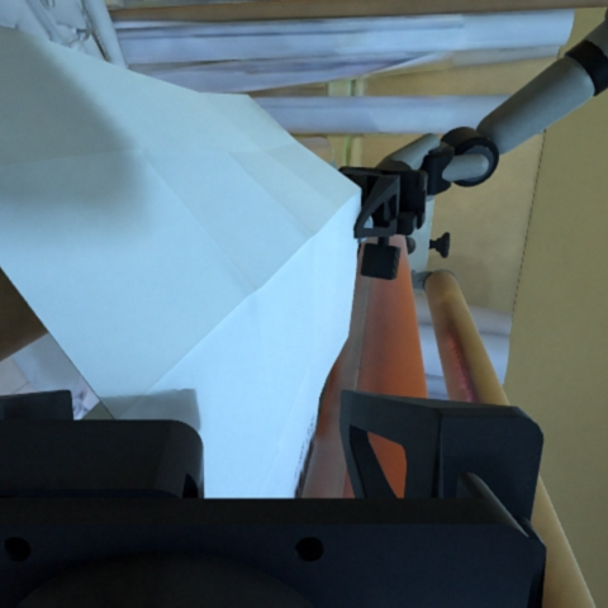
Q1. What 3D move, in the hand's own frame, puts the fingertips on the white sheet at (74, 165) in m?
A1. 0.051 m to the left; 0.078 m up; 0.044 m forward.

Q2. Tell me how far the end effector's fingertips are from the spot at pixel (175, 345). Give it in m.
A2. 0.026 m.

